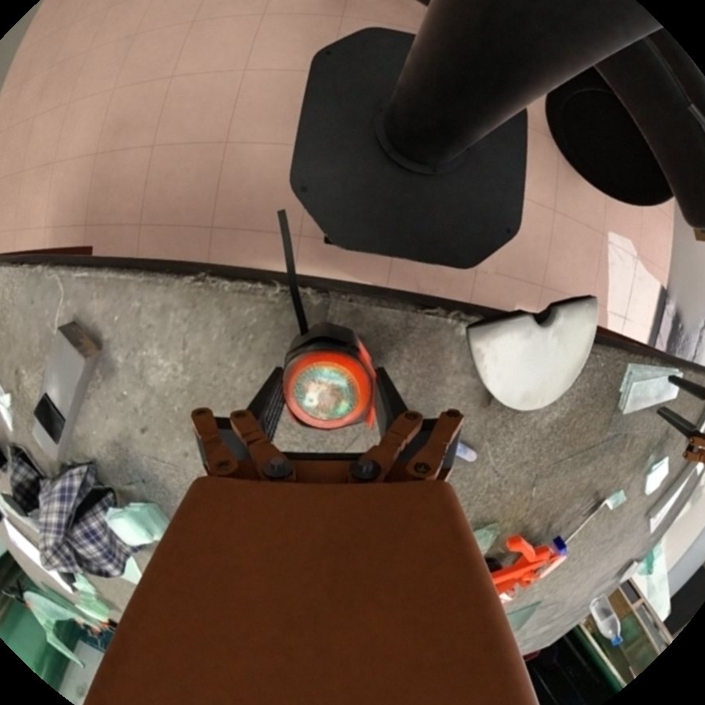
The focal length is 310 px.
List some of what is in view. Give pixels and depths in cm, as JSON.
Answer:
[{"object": "grey rectangular block", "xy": [65, 392], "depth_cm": 21.8}, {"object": "black glass square", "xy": [50, 420], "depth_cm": 22.1}, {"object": "half round slab", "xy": [531, 345], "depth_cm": 23.8}, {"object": "plaid rag", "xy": [77, 525], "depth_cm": 24.7}, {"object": "orange caulking gun", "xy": [545, 562], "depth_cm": 31.6}]

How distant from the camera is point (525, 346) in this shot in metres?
0.238

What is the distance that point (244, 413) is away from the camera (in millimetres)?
129

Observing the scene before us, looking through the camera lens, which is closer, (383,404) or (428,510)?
(428,510)

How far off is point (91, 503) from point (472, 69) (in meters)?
0.644

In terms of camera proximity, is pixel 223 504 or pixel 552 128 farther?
pixel 552 128

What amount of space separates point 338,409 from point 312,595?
13.7 centimetres

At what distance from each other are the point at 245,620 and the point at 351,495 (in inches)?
1.75

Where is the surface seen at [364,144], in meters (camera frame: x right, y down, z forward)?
(0.027, -0.377, 0.477)

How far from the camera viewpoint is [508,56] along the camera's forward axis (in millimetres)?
144

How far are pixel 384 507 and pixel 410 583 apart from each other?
24mm

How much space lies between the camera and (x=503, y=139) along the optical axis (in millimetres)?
477

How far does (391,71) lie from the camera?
1.397 ft

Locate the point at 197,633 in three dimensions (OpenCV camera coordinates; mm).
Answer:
(-28, 54, 36)

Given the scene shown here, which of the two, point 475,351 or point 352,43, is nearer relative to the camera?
point 475,351

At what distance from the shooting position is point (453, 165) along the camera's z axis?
19.10 inches

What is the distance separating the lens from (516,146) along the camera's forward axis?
0.482 metres

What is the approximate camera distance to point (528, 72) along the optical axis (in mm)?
153
